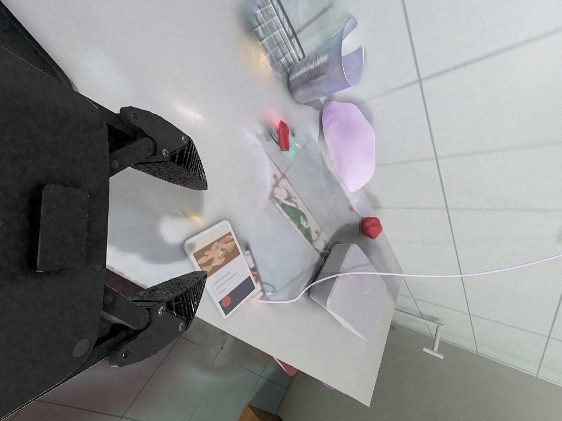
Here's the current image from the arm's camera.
Is the mobile phone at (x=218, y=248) still farther away than 0.4 m along the line the tool tip is pointing?
a: No b: Yes
a: No
What horizontal-and-vertical displacement aligns the gripper with the beaker?
a: 0.151 m to the left, 0.302 m down b: 0.151 m to the right, 0.302 m up c: 0.151 m to the left, 0.302 m up d: 0.151 m to the right, 0.302 m down
b: 0.151 m to the right, 0.302 m up
Nearer to the end effector: the surface at (x=271, y=308) or the surface at (x=180, y=240)?
a: the surface at (x=271, y=308) b: the surface at (x=180, y=240)
b: the surface at (x=180, y=240)
How much distance separates the camera from the surface at (x=202, y=159)?
a: 0.180 m b: 0.715 m c: 0.359 m d: 1.423 m
c: 0.359 m
